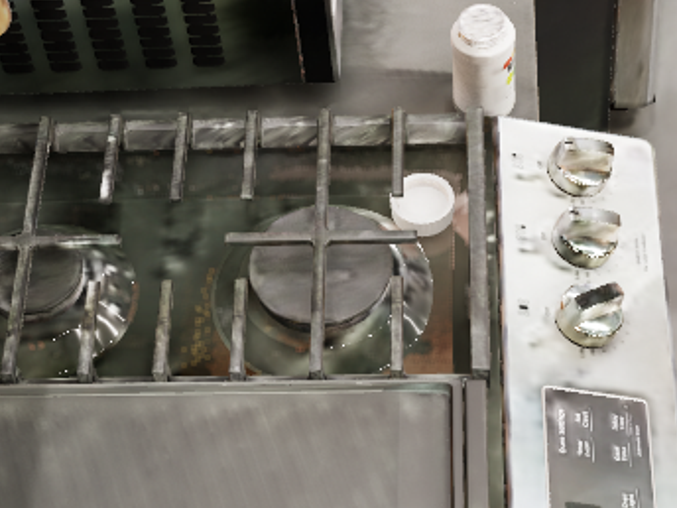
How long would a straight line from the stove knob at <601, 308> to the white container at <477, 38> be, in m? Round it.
~0.3 metres.
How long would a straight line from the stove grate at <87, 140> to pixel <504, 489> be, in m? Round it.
~0.5 metres.
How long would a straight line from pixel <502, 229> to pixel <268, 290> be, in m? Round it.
~0.2 metres.
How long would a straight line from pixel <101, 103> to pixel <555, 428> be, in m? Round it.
~0.5 metres.
